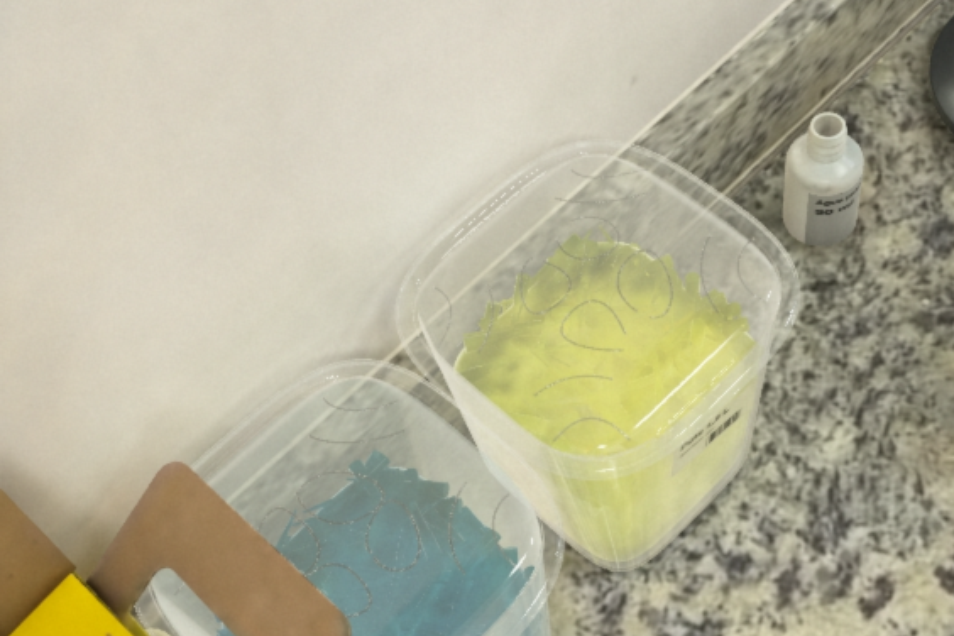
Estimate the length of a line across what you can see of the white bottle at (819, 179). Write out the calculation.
Actual size: about 3.7 cm
Edge pixels: (785, 177), (860, 182)
Size in the image = sqrt((860 - 785)^2 + (182 - 177)^2) = 75 px
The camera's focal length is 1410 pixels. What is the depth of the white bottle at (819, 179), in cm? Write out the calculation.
Distance from the camera = focal length * actual size / size in the image = 1410 * 3.7 / 75 = 69.6 cm
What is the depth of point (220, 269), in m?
0.522
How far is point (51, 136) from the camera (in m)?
0.428
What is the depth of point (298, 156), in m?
0.518
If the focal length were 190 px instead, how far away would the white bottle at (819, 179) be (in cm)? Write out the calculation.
Distance from the camera = focal length * actual size / size in the image = 190 * 3.7 / 75 = 9.4 cm
